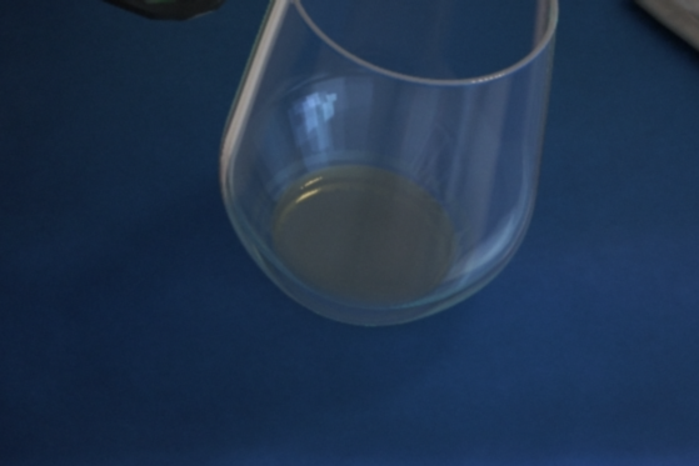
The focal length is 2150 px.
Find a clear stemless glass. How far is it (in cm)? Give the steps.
Pixel: (390, 121)
Endpoints: (219, 163), (541, 163)
Size in the image = 541 - 219 = 322 px
Real size ≈ 8.7 cm
Distance from the camera = focal length * real size / size in the image = 2150 * 8.7 / 322 = 58.1 cm
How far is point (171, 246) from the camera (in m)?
0.612
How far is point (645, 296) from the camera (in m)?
0.634
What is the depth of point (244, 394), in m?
0.585
